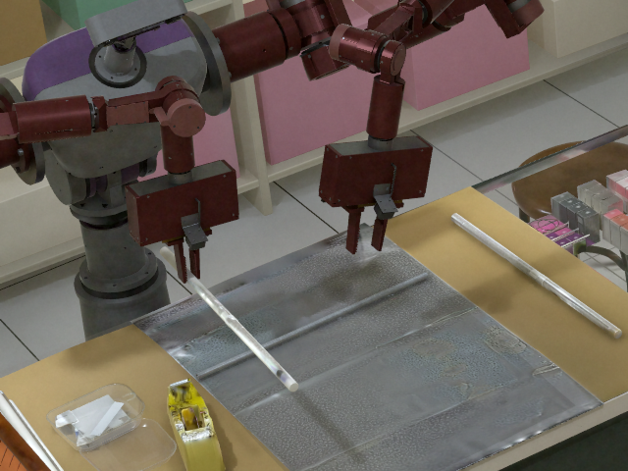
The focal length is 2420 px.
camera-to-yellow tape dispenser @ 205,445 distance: 3.47 m
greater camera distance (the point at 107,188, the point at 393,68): the point at 107,188
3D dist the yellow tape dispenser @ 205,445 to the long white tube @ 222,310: 0.21 m
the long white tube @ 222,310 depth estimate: 3.56 m
